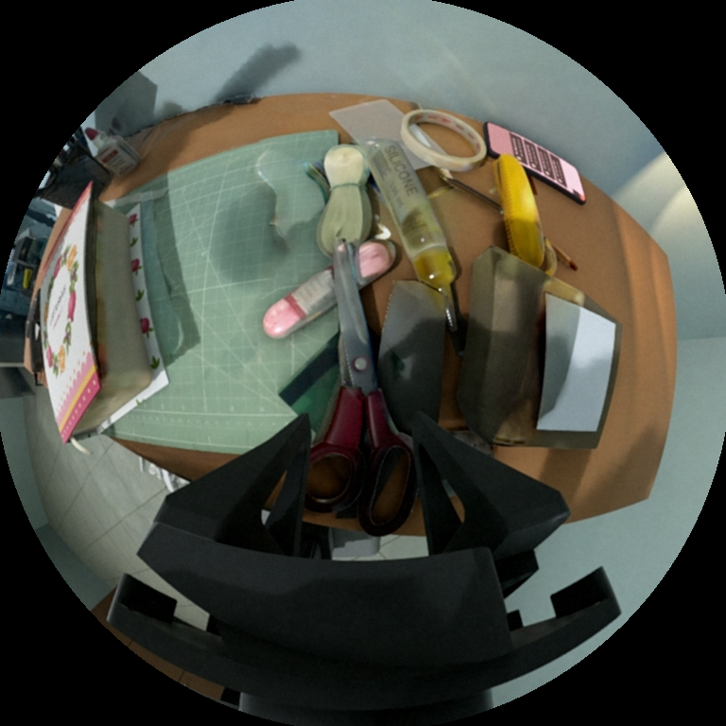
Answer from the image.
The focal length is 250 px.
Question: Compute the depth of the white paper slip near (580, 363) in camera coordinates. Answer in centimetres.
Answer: About 13.9 centimeters from the camera.

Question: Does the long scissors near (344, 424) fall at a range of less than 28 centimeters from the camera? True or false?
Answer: true

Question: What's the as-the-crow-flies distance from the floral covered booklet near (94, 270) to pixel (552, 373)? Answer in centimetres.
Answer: About 36.5 centimeters.

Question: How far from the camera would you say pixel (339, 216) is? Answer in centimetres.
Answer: Pixel (339, 216) sits about 16.5 centimeters away.

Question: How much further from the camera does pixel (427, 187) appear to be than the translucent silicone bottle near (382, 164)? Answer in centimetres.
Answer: Roughly 3.0 centimeters farther from the camera.

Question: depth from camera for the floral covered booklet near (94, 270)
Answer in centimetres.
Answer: The camera is 11.8 centimeters from the floral covered booklet near (94, 270).

